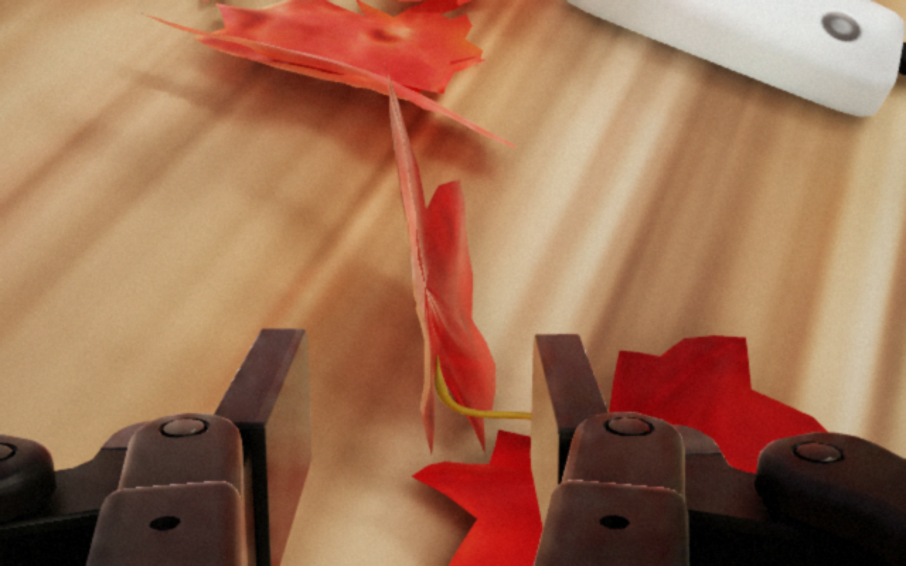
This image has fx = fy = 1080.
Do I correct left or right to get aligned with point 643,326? Going by the photo, right.
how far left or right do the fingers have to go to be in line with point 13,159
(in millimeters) Estimate: 148 millimeters left.
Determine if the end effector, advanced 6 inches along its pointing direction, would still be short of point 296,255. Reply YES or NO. YES
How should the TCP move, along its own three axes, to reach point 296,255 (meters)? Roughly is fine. You'd move 0.05 meters left, 0.03 meters down and 0.21 meters forward.
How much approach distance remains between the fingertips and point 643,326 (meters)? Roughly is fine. 0.21 meters forward.
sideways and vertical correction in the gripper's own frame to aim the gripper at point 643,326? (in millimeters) Shift 72 millimeters right and 55 millimeters down.
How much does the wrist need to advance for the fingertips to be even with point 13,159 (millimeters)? Around 222 millimeters forward.
